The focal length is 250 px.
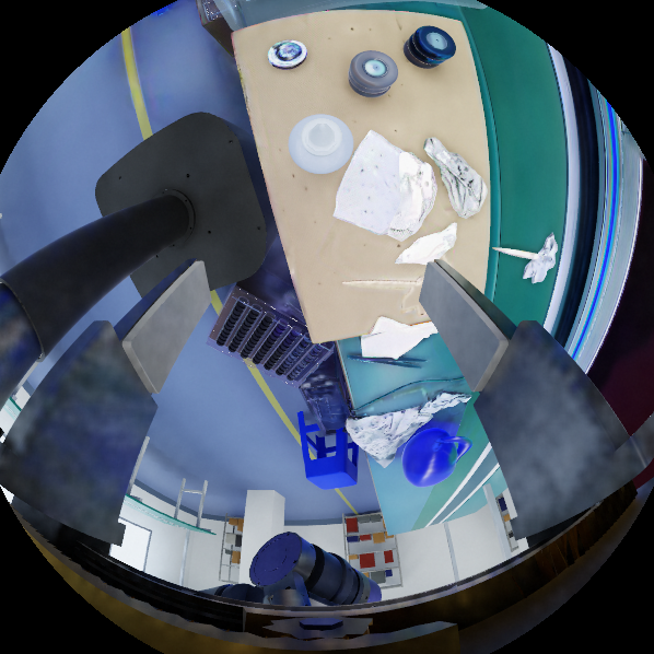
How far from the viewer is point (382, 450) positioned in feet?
1.806

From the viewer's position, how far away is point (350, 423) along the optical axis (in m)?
0.486

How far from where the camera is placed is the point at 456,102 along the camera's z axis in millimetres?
171

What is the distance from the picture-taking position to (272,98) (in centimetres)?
17.6

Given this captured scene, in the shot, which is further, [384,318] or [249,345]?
[249,345]

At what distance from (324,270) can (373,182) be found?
119mm

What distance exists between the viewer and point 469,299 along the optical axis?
0.062 m

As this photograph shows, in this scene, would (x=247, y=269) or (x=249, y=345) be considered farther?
(x=249, y=345)

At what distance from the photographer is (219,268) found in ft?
2.455

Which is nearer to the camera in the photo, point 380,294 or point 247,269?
point 380,294

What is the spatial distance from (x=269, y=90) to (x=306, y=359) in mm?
1006

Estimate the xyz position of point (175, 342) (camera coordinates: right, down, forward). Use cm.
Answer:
(-4.4, 0.5, 6.4)

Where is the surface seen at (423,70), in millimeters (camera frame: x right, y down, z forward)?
(104, -277, 152)

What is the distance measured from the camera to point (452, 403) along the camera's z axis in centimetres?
46.8

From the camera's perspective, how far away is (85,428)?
0.029 metres

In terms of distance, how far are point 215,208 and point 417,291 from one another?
0.630m

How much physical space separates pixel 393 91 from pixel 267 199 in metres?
0.653
